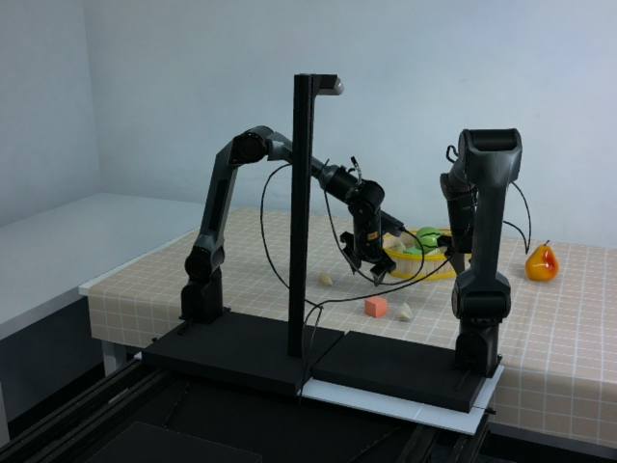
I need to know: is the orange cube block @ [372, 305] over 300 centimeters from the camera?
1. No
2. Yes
1
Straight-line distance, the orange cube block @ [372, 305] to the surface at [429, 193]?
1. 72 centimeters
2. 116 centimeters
1
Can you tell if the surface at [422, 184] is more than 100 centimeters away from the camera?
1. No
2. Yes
2
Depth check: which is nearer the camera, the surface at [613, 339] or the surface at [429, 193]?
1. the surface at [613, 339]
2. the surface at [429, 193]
1
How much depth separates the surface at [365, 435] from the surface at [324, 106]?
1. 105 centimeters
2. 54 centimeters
1
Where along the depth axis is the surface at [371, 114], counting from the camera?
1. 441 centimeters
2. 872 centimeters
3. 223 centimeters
3
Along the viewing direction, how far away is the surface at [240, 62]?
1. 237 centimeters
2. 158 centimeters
1
